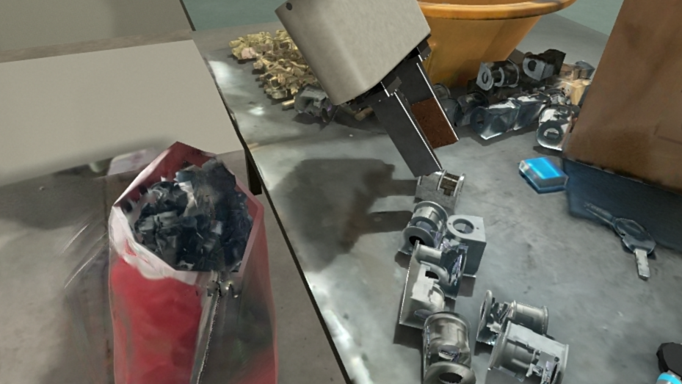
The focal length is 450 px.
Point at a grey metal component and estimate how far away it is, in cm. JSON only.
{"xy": [313, 95], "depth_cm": 52.1}
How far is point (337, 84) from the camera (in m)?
0.327
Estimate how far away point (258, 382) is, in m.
0.819
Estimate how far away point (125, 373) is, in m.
0.788
